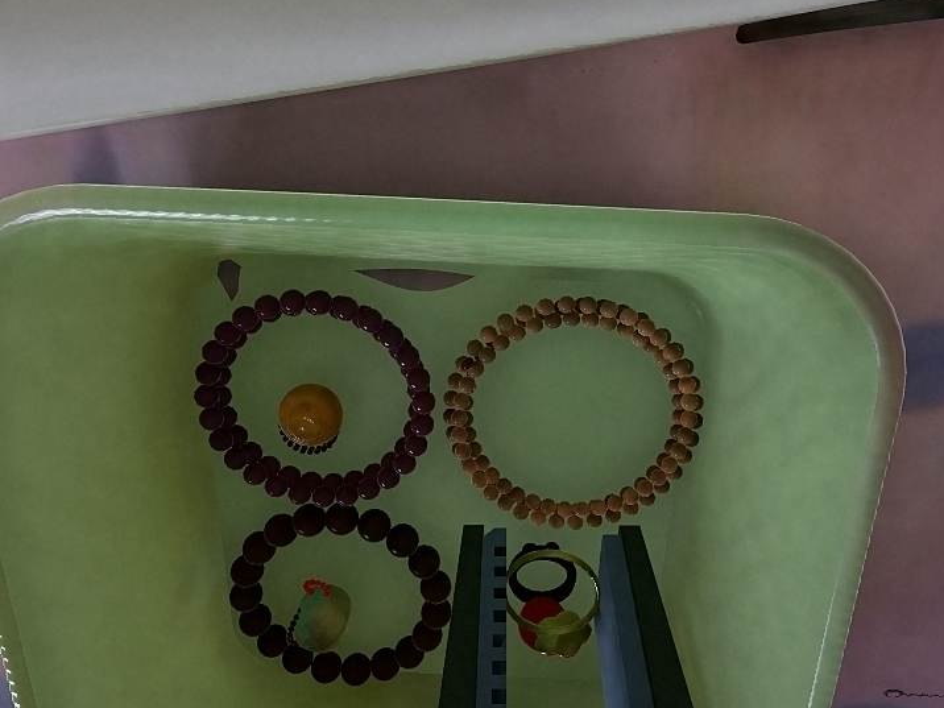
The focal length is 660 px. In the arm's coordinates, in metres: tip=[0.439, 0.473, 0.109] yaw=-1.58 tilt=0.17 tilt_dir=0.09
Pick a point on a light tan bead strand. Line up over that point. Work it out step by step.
Light tan bead strand: pixel (454, 431)
Spot straight below the gripper: (539, 414)
Gap right in the picture: about -0.021 m
Gap up in the picture: about 0.001 m
Picture right, in the arm's axes = (cos(yaw), sin(yaw)) = (cos(-1.58), sin(-1.58)) = (-0.009, -1.000)
Picture up, in the arm's axes = (-sin(yaw), cos(yaw)) = (1.000, -0.009)
Move = gap right * picture right + gap up * picture up = -0.021 * (-0.009, -1.000) + 0.001 * (1.000, -0.009) = (0.001, 0.021) m
New position = tip + move = (0.439, 0.473) + (0.001, 0.021) = (0.440, 0.494) m
Length of the move = sqrt(0.001^2 + 0.021^2) = 0.021 m
Lined up already (within 0.02 m)? 0.021 >= 0.02, so no
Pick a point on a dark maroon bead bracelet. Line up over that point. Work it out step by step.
Dark maroon bead bracelet: pixel (256, 473)
Spot straight below the gripper: (539, 414)
Gap right in the picture: about -0.072 m
Gap up in the picture: about -0.011 m
Picture right, in the arm's axes = (cos(yaw), sin(yaw)) = (cos(-1.58), sin(-1.58)) = (-0.009, -1.000)
Picture up, in the arm's axes = (-sin(yaw), cos(yaw)) = (1.000, -0.009)
Move = gap right * picture right + gap up * picture up = -0.072 * (-0.009, -1.000) + (-0.011) * (1.000, -0.009) = (-0.010, 0.072) m
New position = tip + move = (0.439, 0.473) + (-0.010, 0.072) = (0.429, 0.545) m
Length of the move = sqrt((-0.010)^2 + 0.072^2) = 0.073 m
Lined up already (within 0.02 m)? 0.073 >= 0.02, so no
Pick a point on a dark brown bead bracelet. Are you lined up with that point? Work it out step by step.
Dark brown bead bracelet: pixel (346, 524)
Spot straight below the gripper: (539, 414)
Gap right in the picture: about -0.051 m
Gap up in the picture: about -0.026 m
Picture right, in the arm's axes = (cos(yaw), sin(yaw)) = (cos(-1.58), sin(-1.58)) = (-0.009, -1.000)
Picture up, in the arm's axes = (-sin(yaw), cos(yaw)) = (1.000, -0.009)
Move = gap right * picture right + gap up * picture up = -0.051 * (-0.009, -1.000) + (-0.026) * (1.000, -0.009) = (-0.026, 0.051) m
New position = tip + move = (0.439, 0.473) + (-0.026, 0.051) = (0.413, 0.524) m
Length of the move = sqrt((-0.026)^2 + 0.051^2) = 0.057 m
Lined up (within 0.02 m)? 0.057 >= 0.02, so no
